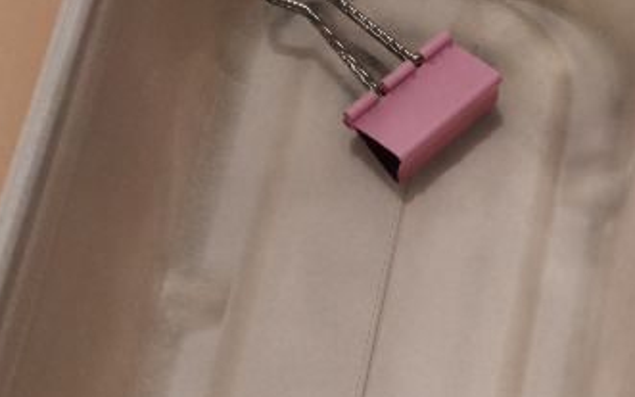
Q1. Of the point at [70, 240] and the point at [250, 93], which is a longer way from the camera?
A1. The point at [250, 93].

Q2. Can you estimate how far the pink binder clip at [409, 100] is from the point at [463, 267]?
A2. About 3.2 cm.

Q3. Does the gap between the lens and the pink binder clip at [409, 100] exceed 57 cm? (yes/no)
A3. No.

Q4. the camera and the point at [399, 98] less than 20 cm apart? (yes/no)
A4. No.

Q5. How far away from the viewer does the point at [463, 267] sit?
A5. About 39.5 cm.

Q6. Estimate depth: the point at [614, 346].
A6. About 37.2 cm.

